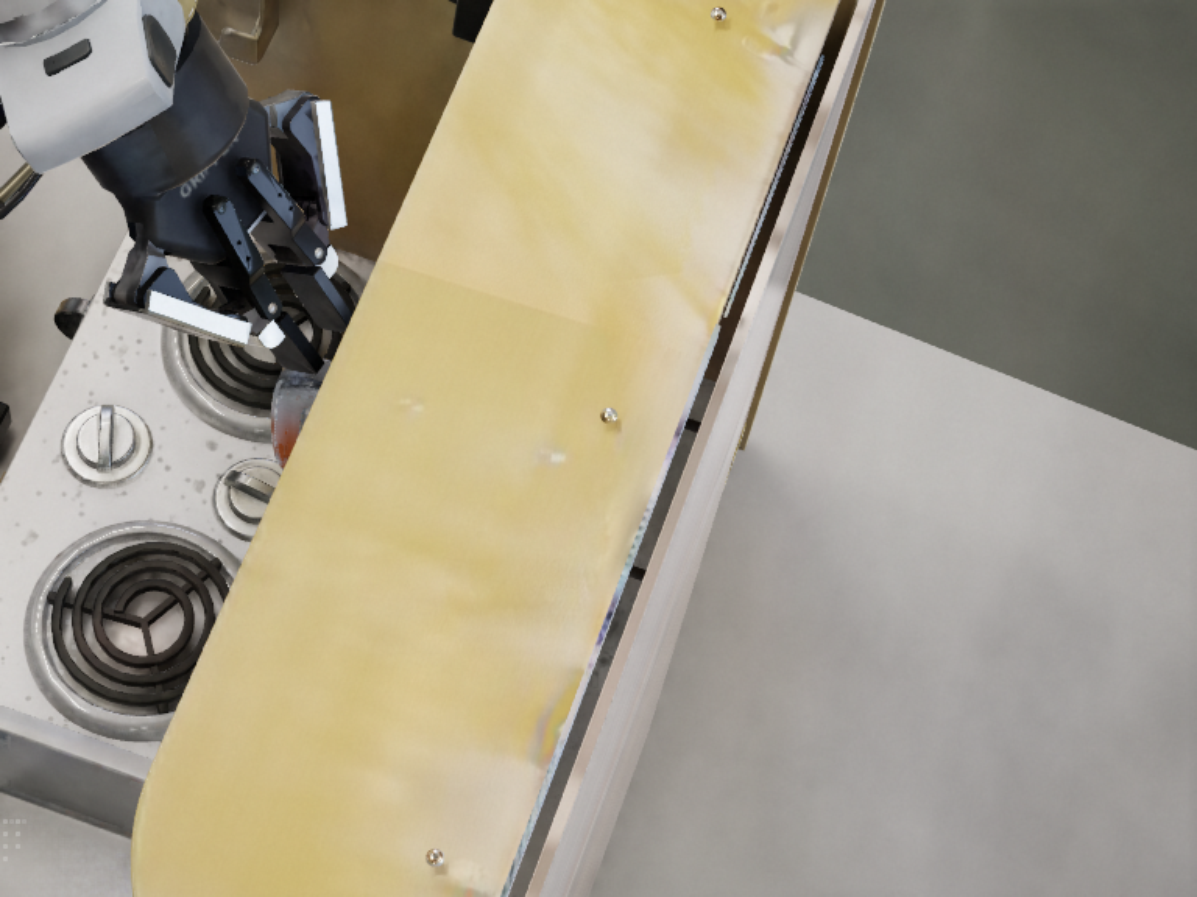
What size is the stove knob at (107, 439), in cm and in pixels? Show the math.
Physical size ≈ 3.7 cm
Edges: (85, 463), (127, 419)
Size in pixels = √((127 - 85)² + (463 - 419)²) = 61 px
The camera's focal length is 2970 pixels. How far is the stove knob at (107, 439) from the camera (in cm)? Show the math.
Distance from the camera = focal length × physical size / size in pixels = 2970 × 3.7 / 61 = 180.1 cm
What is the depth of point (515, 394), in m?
1.304
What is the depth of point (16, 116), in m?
1.155
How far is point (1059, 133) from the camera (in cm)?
260.4
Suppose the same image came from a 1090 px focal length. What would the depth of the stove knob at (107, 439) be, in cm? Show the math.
Distance from the camera = focal length × physical size / size in pixels = 1090 × 3.7 / 61 = 66.1 cm
